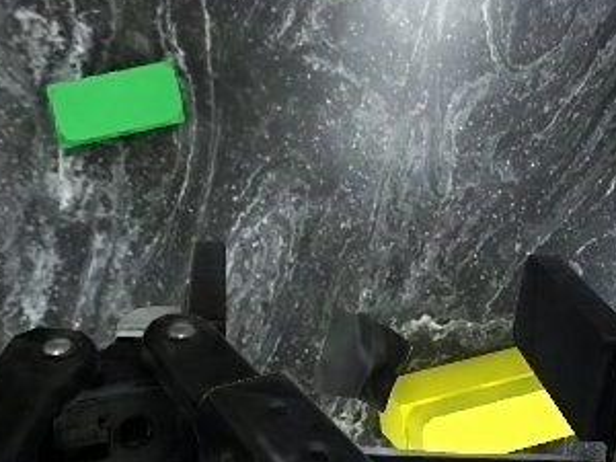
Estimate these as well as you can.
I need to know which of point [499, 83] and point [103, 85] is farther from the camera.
point [499, 83]
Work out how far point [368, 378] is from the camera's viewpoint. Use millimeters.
427 mm
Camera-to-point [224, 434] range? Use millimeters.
91 mm
